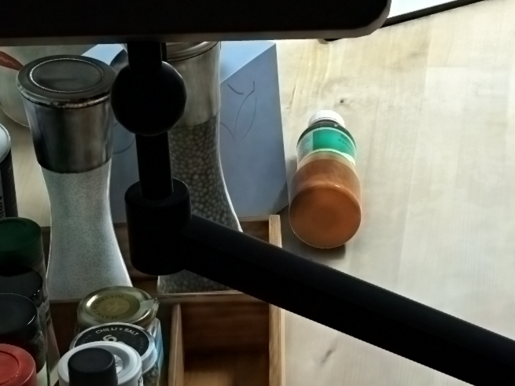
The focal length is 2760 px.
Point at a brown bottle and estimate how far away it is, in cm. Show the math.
Position in the image: (332, 190)
Edges: (291, 184), (360, 184)
Size in pixels = 360 − 291 = 69 px
True size ≈ 4.9 cm
Depth = focal length × true size / size in pixels = 2760 × 4.9 / 69 = 196.0 cm
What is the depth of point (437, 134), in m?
2.090
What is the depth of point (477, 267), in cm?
192.2
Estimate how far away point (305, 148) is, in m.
2.005
